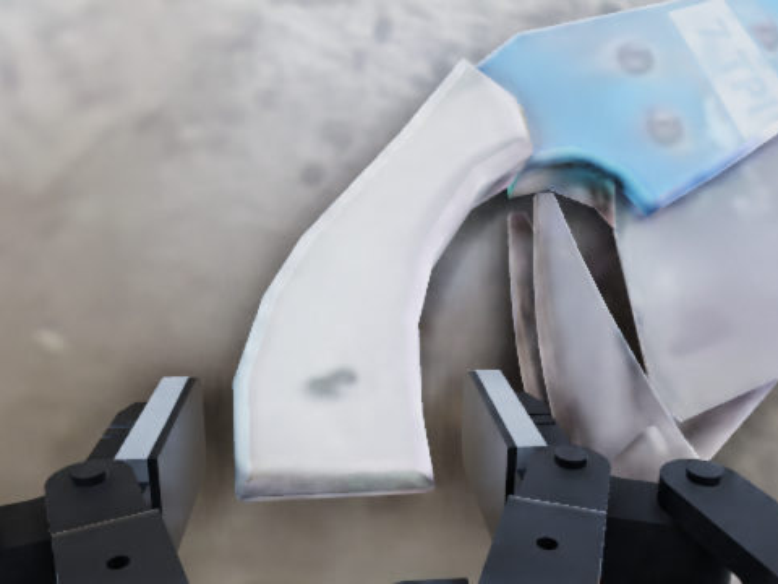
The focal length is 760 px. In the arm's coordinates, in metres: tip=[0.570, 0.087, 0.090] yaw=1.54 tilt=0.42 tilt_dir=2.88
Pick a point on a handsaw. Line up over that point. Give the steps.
Handsaw: pixel (748, 276)
Spot straight below the gripper: (329, 421)
Gap right in the picture ≈ 0.087 m
Gap up in the picture ≈ 0.028 m
Picture right, in the arm's axes = (cos(yaw), sin(yaw)) = (cos(1.54), sin(1.54)) = (0.031, 1.000)
Picture up, in the arm's axes = (-sin(yaw), cos(yaw)) = (-1.000, 0.031)
Move = gap right × picture right + gap up × picture up = 0.087 × (0.031, 1.000) + 0.028 × (-1.000, 0.031) = (-0.025, 0.088) m
Goal = tip + move = (0.570, 0.087) + (-0.025, 0.088) = (0.545, 0.175) m
Length of the move = √((-0.025)² + 0.088²) = 0.091 m
Lined up already (within 0.02 m)? 0.091 ≥ 0.02, so no
